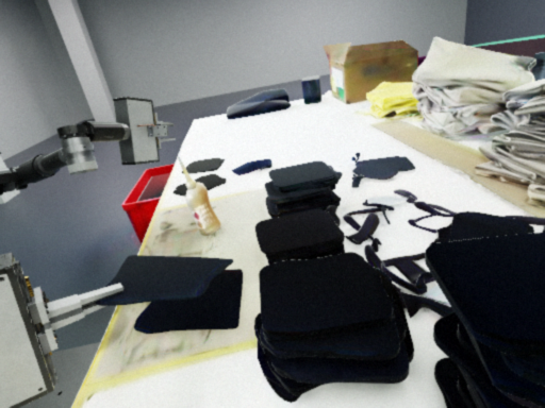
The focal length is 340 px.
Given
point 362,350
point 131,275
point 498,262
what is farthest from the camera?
point 131,275

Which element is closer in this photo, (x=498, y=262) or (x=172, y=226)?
(x=498, y=262)

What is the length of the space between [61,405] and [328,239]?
0.830 metres

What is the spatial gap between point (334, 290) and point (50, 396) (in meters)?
0.908

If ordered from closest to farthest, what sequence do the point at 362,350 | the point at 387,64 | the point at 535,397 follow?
the point at 535,397 < the point at 362,350 < the point at 387,64

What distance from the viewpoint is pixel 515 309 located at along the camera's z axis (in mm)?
242

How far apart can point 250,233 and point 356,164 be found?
41.0 cm

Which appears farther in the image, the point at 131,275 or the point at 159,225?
the point at 159,225

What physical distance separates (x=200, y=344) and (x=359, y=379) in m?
0.222

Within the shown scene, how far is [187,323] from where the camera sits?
0.495m

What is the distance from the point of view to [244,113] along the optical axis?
5.999 feet

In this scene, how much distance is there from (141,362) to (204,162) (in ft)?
2.739

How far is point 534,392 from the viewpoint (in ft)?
0.725

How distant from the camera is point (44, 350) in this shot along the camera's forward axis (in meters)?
0.357

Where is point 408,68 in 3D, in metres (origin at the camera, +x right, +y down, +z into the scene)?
(0.643, -0.643, 1.607)

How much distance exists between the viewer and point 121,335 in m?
0.501

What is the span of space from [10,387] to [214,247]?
0.383m

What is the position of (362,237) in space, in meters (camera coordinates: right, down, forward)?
(0.164, 0.061, 0.618)

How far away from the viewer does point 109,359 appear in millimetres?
462

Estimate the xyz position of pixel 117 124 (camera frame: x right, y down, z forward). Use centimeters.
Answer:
(-34.2, -17.5, 74.9)

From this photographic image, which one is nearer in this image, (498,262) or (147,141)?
(498,262)

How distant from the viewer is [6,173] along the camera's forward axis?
2.715ft

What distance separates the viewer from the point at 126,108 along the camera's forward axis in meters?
0.770
